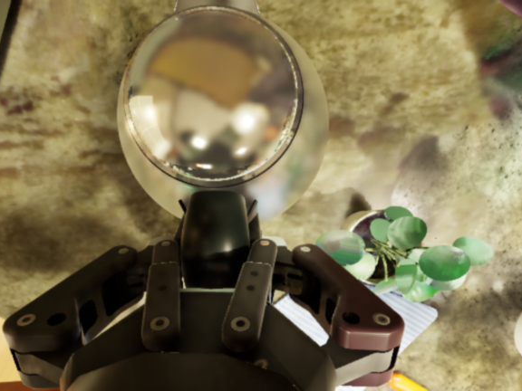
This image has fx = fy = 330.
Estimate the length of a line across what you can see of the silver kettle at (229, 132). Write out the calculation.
Actual span: about 12.5 cm
Opposite edges: (173, 12), (270, 219)
Span in pixels = sqrt((270 - 173)^2 + (219 - 12)^2) = 229 px
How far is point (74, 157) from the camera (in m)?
0.41
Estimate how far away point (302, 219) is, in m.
0.42
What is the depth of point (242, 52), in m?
0.13
